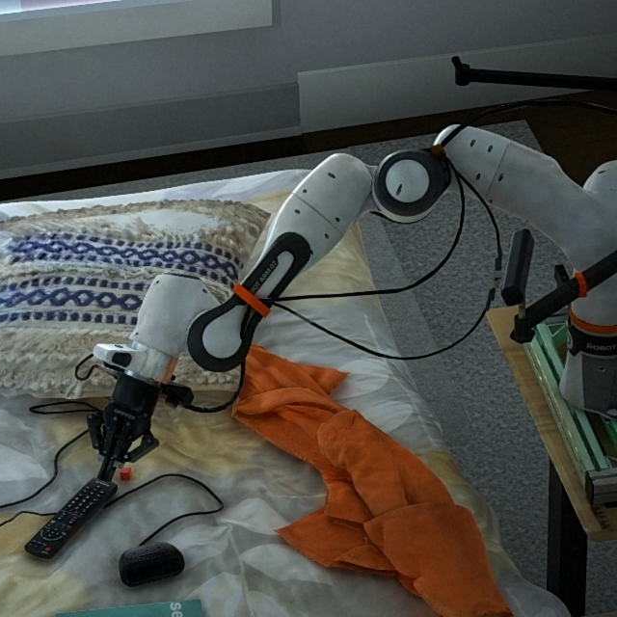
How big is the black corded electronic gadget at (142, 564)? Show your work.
Physical size: about 10.5 cm
Endpoints: (118, 570), (182, 555)
Size in the image = sqrt((182 - 118)^2 + (570 - 555)^2) = 66 px
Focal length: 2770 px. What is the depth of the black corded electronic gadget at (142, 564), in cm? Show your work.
Depth = focal length * physical size / size in the image = 2770 * 10.5 / 66 = 440.7 cm
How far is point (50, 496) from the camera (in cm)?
464.5
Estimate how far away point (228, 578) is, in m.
4.399
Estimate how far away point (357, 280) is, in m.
5.152
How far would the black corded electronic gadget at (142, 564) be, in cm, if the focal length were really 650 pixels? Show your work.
Depth = focal length * physical size / size in the image = 650 * 10.5 / 66 = 103.4 cm
